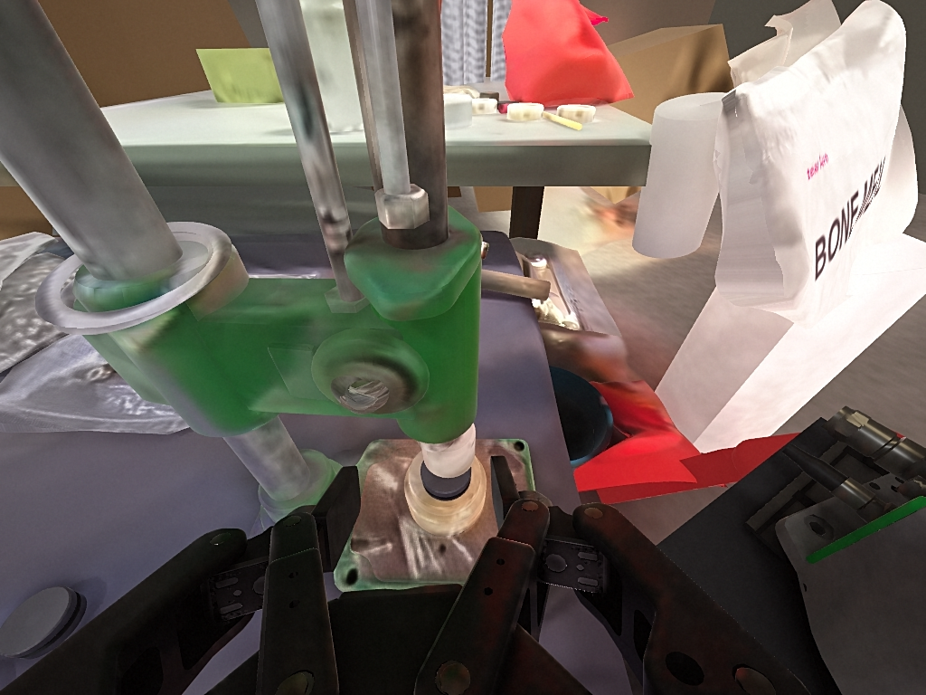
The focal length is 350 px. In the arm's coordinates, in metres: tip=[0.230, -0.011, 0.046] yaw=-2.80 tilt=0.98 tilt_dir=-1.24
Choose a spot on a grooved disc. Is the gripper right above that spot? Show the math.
Grooved disc: pixel (21, 636)
Where the gripper would land: (439, 560)
Error right in the image ≈ -0.244 m
Error up in the image ≈ -0.027 m
Image right, in the arm's axes = (cos(yaw), sin(yaw)) = (cos(-2.80), sin(-2.80)) = (-0.942, -0.335)
Image up, in the arm's axes = (-sin(yaw), cos(yaw)) = (0.335, -0.942)
Move = error right · image right + error up · image up = -0.244 · (-0.942, -0.335) + (-0.027) · (0.335, -0.942) = (0.221, 0.107) m
New position = tip + move = (0.230, -0.011) + (0.221, 0.107) = (0.451, 0.096) m
Length of the move = √(0.221² + 0.107²) = 0.246 m
Lined up (within 0.02 m)? 0.246 ≥ 0.02, so no
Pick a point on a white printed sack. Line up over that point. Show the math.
White printed sack: pixel (793, 278)
Where the gripper would land: (439, 560)
Error right in the image ≈ 0.359 m
Error up in the image ≈ 0.208 m
Image right, in the arm's axes = (cos(yaw), sin(yaw)) = (cos(-2.80), sin(-2.80)) = (-0.942, -0.335)
Image up, in the arm's axes = (-sin(yaw), cos(yaw)) = (0.335, -0.942)
Move = error right · image right + error up · image up = 0.359 · (-0.942, -0.335) + 0.208 · (0.335, -0.942) = (-0.268, -0.316) m
New position = tip + move = (0.230, -0.011) + (-0.268, -0.316) = (-0.038, -0.327) m
Length of the move = √((-0.268)² + (-0.316)²) = 0.414 m
Lined up before the move (within 0.02 m)? 0.414 ≥ 0.02, so no
